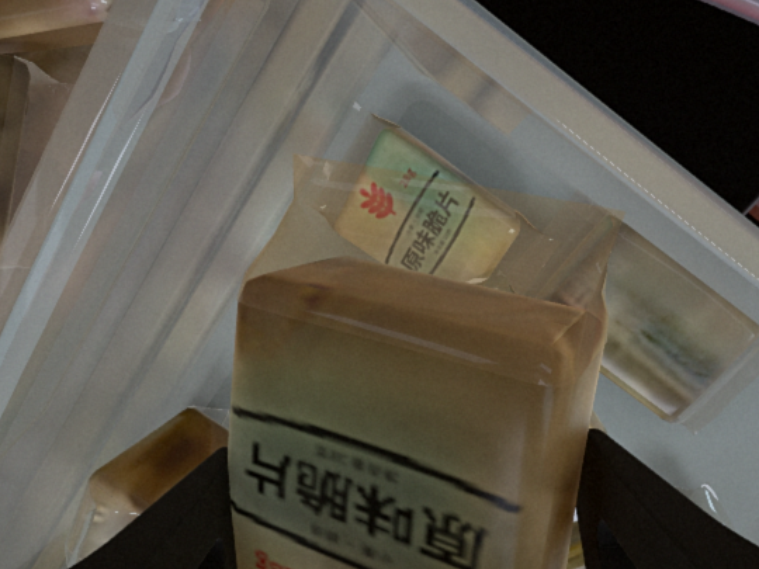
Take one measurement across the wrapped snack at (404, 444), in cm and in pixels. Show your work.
Real span ≈ 5.3 cm
Edges: (229, 415), (580, 475)
Span in the image = √((580 - 229)² + (475 - 415)²) = 356 px
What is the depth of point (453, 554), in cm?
9.1
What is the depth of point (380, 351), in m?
0.09
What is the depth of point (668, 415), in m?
0.26
